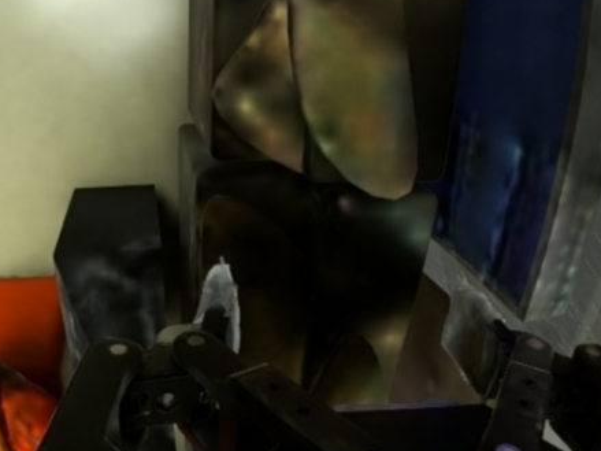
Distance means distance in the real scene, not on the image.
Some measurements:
distance from the spot at pixel (227,358) to the spot at pixel (86,56) ... 0.179 metres
nearest to cam (the spot at pixel (500,66)|the spot at pixel (23,278)) ... the spot at pixel (500,66)
the spot at pixel (86,56) depth (from camera) ... 0.210 metres
the spot at pixel (467,214) vs the spot at pixel (227,358) nearer camera ... the spot at pixel (227,358)
camera-nearest of the spot at pixel (229,361) and the spot at pixel (10,174) ... the spot at pixel (229,361)
